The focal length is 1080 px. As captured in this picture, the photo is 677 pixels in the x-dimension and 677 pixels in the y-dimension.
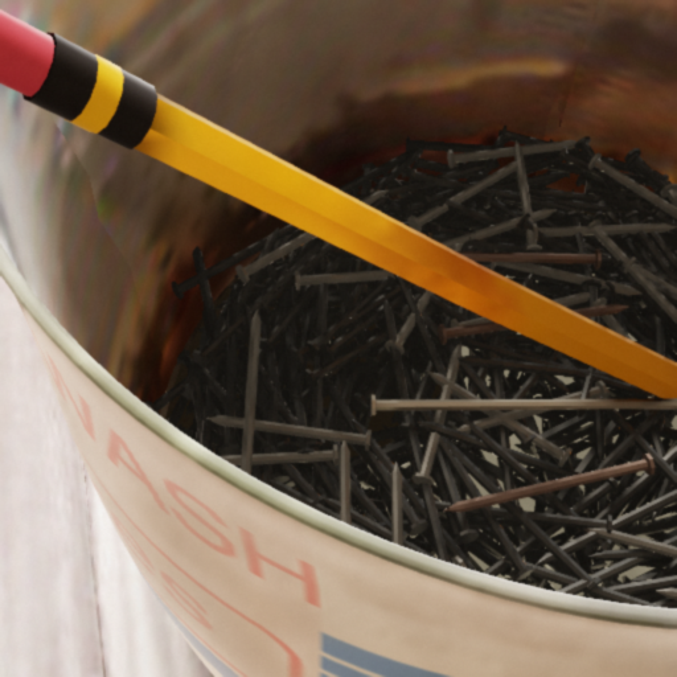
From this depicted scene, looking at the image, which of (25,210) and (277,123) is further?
(277,123)

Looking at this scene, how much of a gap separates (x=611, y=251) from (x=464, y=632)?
0.139m

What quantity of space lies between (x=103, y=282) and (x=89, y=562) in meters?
0.074

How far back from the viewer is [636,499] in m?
0.218

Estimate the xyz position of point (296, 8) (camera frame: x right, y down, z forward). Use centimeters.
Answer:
(-0.8, -6.3, 20.6)

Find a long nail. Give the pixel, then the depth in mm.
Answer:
[565,406], 206 mm

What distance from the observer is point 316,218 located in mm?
149

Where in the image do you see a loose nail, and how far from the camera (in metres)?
(253,361), 0.213 metres

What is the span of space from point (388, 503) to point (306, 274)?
55mm

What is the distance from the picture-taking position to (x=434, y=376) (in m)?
0.212

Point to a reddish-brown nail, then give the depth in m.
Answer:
(451,331), 0.213 m

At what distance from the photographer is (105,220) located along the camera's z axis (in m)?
0.183

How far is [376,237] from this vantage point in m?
0.155

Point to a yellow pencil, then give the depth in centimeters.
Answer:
(471, 286), 16.9 centimeters

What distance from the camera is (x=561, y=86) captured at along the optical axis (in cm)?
24.9

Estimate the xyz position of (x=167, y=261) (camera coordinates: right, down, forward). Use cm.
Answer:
(-3.5, -1.6, 22.2)

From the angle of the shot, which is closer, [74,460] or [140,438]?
[140,438]

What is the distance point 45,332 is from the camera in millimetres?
98

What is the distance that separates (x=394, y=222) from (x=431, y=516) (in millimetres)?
64

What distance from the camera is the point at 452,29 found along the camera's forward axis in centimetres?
23.5

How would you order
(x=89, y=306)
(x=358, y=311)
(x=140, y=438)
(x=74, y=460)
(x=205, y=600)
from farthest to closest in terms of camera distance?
(x=74, y=460), (x=358, y=311), (x=89, y=306), (x=205, y=600), (x=140, y=438)
